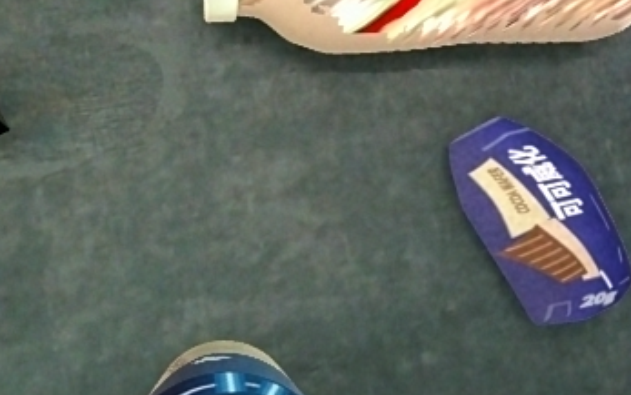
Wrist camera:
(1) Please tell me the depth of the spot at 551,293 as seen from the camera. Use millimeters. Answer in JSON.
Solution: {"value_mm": 288}
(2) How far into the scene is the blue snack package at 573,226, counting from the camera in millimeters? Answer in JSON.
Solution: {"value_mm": 294}
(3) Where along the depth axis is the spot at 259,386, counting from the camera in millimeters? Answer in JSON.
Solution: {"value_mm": 115}
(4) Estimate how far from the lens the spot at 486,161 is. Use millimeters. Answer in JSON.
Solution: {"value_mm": 301}
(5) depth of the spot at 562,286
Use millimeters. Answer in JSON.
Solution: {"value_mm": 289}
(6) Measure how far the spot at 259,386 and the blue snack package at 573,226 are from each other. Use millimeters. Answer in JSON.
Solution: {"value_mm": 234}
